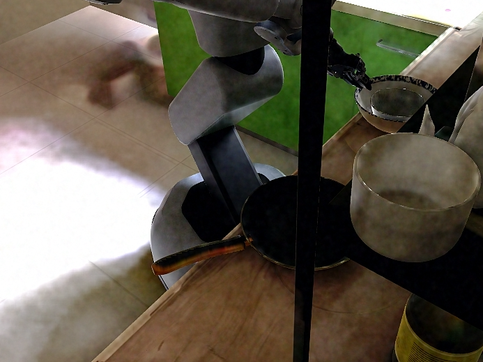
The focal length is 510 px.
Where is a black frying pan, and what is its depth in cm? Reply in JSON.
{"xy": [271, 224], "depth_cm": 91.2}
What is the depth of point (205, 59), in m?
1.21
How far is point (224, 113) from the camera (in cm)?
122.9
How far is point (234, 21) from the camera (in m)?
1.06
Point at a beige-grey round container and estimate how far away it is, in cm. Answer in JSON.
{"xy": [401, 179], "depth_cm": 51.9}
